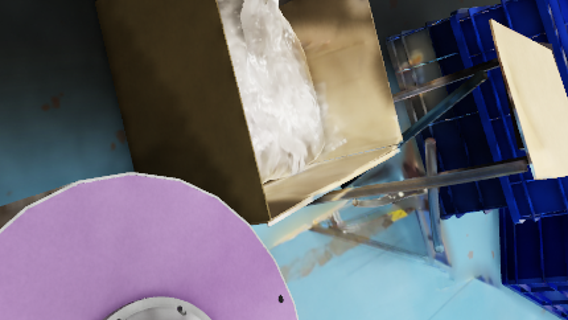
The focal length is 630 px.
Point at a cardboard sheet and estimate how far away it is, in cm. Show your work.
Position in the image: (530, 60)
Endpoints: (519, 34), (563, 175)
Size in pixels = √((563 - 519)² + (175 - 34)²) = 148 px
True size ≈ 29.9 cm
Distance = focal length · true size / size in pixels = 630 · 29.9 / 148 = 127.3 cm
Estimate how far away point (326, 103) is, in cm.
142.0
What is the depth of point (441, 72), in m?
1.85
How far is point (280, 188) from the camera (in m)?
1.24
